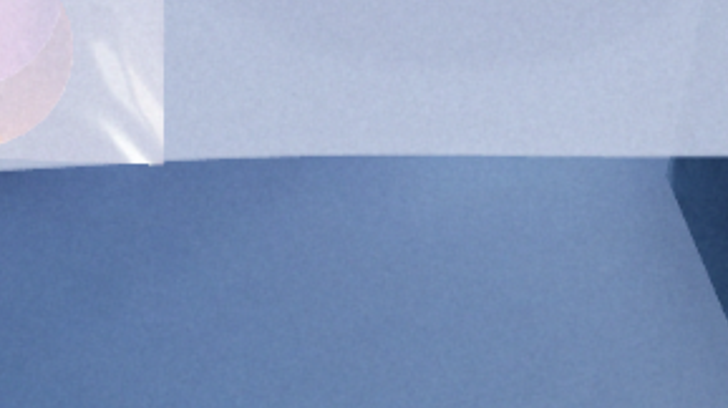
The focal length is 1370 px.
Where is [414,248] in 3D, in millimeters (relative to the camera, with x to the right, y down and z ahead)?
(4, 4, 110)

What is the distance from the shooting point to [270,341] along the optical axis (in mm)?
109

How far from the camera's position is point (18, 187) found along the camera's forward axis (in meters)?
0.11

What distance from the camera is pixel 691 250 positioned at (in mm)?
112

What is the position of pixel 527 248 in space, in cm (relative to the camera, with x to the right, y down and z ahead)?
(1.3, 0.4, 11.1)

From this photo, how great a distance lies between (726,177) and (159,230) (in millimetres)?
49

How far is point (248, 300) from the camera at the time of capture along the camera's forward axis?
10.9cm

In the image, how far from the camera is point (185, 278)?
10.8cm

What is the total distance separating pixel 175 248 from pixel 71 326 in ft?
0.03

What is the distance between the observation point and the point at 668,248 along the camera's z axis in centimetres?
11.2

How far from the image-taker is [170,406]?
10.8 centimetres

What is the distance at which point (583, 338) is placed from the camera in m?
0.11

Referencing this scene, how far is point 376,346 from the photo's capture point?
110mm

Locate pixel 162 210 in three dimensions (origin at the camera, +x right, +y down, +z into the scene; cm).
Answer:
(-1.6, 0.1, 10.9)
